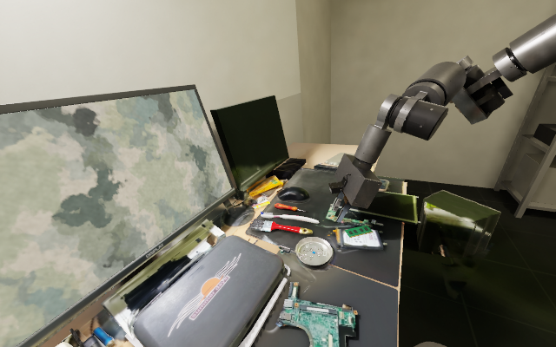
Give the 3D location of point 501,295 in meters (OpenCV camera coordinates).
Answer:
(1.182, 0.645, 1.040)

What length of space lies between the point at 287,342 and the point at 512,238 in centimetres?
187.4

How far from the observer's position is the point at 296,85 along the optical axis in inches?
51.16

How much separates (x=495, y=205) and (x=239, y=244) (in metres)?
2.232

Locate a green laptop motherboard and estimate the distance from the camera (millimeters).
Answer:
(327, 319), 359 millimeters

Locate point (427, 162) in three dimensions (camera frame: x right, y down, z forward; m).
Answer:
(1.520, -0.110, 1.996)

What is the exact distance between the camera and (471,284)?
3.635 feet

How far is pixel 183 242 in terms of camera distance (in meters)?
0.526

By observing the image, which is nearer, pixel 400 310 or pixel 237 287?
pixel 237 287

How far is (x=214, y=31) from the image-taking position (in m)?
0.664

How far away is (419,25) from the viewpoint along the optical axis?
1.597 metres

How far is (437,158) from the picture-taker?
1.942 meters

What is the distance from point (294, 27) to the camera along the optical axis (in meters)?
1.175

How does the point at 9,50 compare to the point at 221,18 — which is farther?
the point at 221,18

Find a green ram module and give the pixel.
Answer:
(364, 230)

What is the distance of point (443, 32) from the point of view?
5.095 ft

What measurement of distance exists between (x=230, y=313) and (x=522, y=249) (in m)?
1.898

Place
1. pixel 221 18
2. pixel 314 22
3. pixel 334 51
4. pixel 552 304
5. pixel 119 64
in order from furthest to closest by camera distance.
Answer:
pixel 334 51
pixel 314 22
pixel 552 304
pixel 221 18
pixel 119 64

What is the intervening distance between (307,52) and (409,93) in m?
1.215
